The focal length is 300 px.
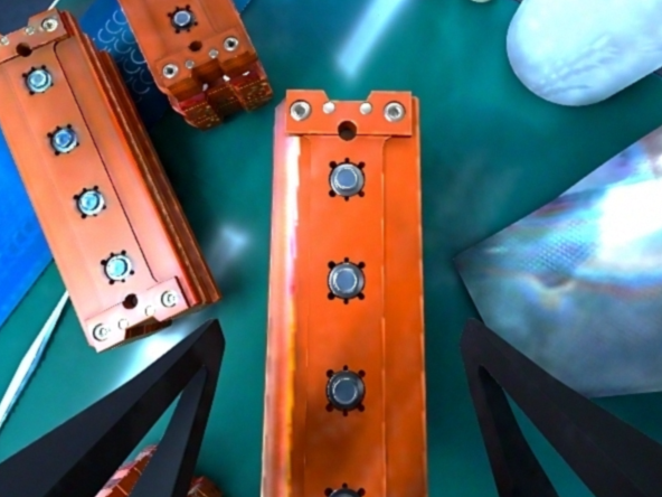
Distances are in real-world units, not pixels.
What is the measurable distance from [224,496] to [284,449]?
0.129m

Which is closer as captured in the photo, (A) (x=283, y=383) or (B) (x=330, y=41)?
(A) (x=283, y=383)

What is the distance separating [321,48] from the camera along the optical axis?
0.221 meters

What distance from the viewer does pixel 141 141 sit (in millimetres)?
203

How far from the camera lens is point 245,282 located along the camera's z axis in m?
0.207

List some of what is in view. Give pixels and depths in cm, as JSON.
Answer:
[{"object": "copper-orange block", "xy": [191, 21], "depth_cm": 17.6}]

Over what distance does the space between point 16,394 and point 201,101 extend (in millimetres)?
224

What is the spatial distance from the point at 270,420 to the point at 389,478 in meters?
0.048

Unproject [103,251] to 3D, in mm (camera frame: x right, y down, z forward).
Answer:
(-122, 1, 165)

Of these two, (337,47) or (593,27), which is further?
(337,47)

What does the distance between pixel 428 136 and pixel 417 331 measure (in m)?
0.156

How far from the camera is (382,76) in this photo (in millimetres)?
218

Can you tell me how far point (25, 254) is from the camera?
211 millimetres

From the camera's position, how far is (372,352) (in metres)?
0.112

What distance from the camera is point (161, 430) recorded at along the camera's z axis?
0.200m

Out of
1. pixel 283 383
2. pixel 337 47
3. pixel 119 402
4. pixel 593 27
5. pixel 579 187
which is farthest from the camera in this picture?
pixel 337 47

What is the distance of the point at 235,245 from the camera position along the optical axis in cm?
20.9

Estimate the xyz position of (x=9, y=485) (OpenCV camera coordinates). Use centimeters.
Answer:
(-5.1, 3.7, 5.0)
